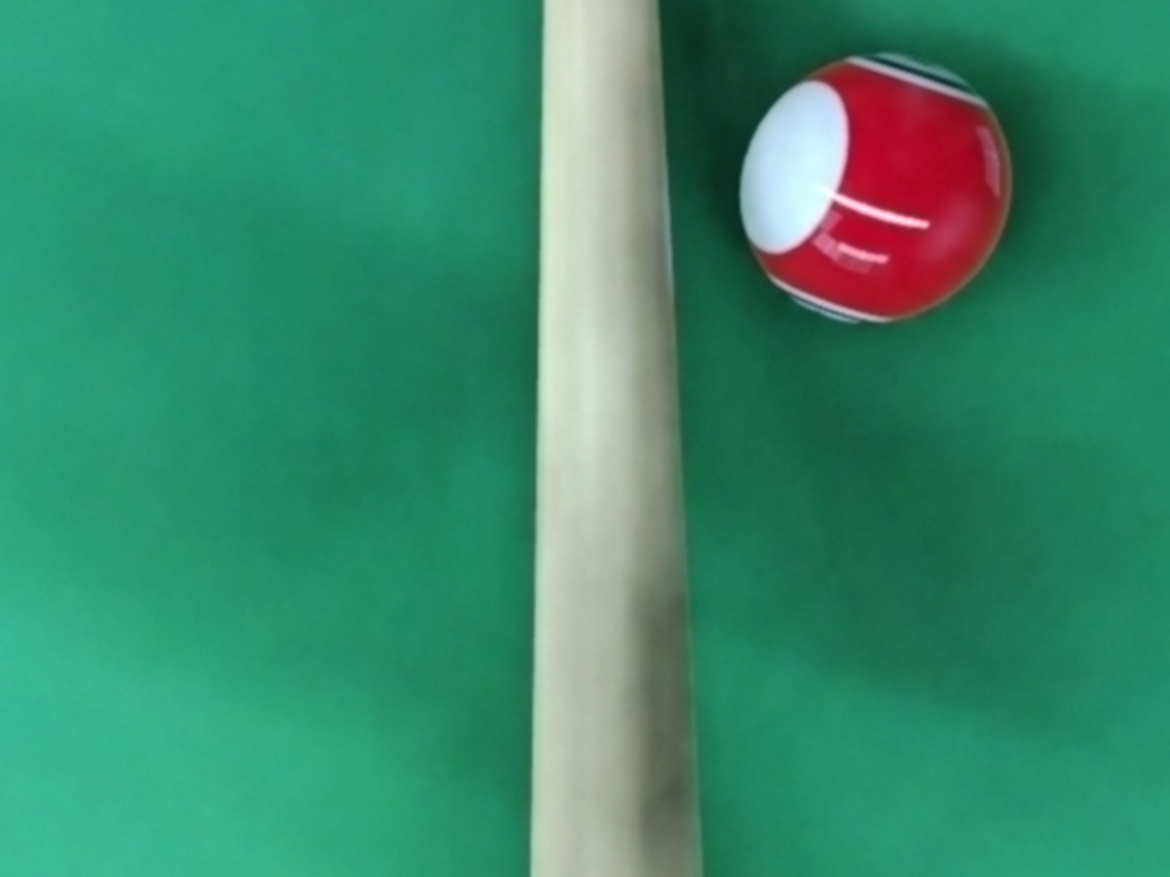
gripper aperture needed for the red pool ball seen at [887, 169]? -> 2.4 cm
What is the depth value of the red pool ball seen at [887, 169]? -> 10.1 cm
